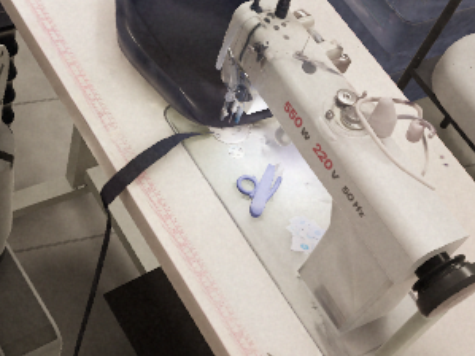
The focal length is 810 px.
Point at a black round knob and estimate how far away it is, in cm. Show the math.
Pixel: (456, 272)
Edges: (416, 299), (472, 262)
Size in pixels = √((472 − 416)² + (299 − 262)²) = 67 px
True size ≈ 7.4 cm
Depth = focal length × true size / size in pixels = 810 × 7.4 / 67 = 89.5 cm
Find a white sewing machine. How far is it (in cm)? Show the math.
Pixel: (366, 164)
Edges: (232, 17), (430, 327)
Size in pixels = √((430 − 232)² + (327 − 17)²) = 368 px
True size ≈ 46.3 cm
Depth = focal length × true size / size in pixels = 810 × 46.3 / 368 = 101.9 cm
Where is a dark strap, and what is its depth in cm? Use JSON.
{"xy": [123, 177], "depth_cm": 117.7}
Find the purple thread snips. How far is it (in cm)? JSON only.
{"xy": [258, 202], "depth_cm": 118.9}
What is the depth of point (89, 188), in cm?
202.4
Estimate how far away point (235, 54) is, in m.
1.115
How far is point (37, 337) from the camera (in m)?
0.551
